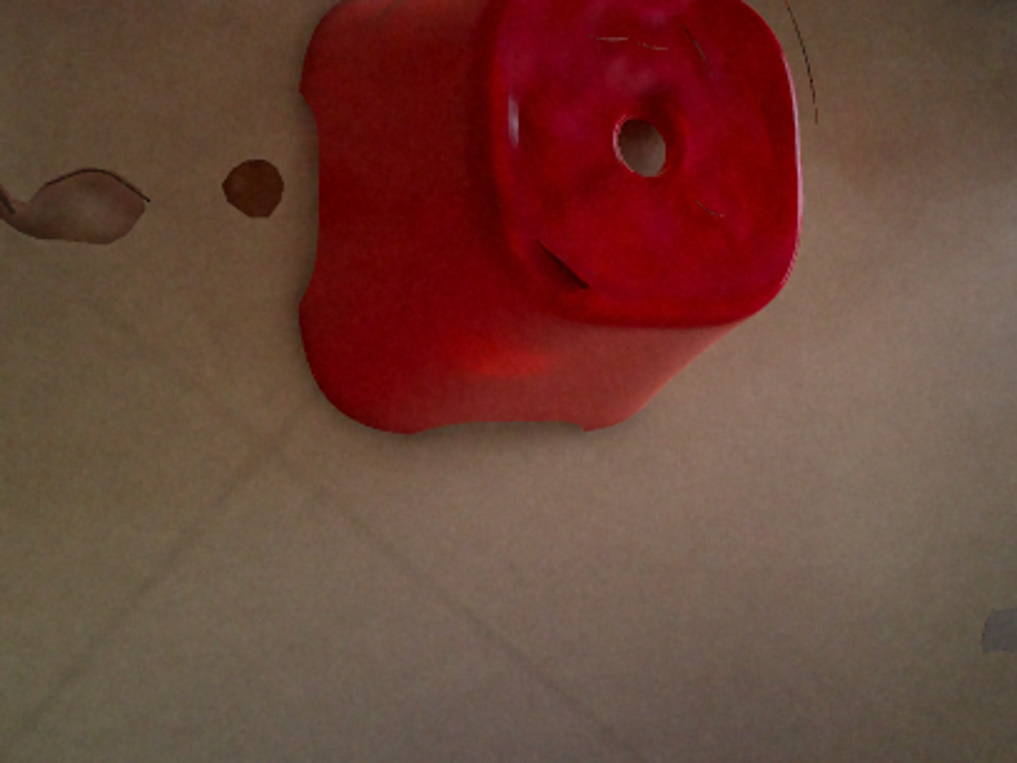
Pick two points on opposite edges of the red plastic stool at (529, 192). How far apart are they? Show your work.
True span ≈ 28.4 cm
Opposite edges: (319, 196), (802, 189)
Apparent span = √((802 - 319)² + (196 - 189)²) = 483 px
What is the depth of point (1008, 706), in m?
1.011
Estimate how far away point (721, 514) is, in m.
0.914
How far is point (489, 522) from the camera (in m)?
0.832
